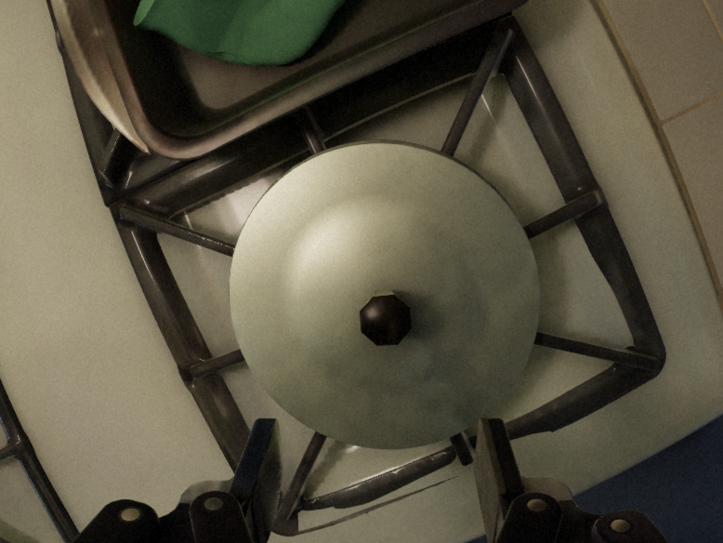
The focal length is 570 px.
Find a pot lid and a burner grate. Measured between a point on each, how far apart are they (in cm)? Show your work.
Pot lid: pixel (382, 284), depth ≈ 26.5 cm
Burner grate: pixel (510, 44), depth ≈ 30.4 cm
Offset in the image plane ≈ 14.4 cm
Depth offset = 30.4 − 26.5 = 3.9 cm
Straight-line distance = √(offset in the image plane² + depth offset²) = √(14.4² + 3.9²) = 14.9 cm
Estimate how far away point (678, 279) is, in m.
0.30
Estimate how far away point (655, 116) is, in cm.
29.8
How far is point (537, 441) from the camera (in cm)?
30.6
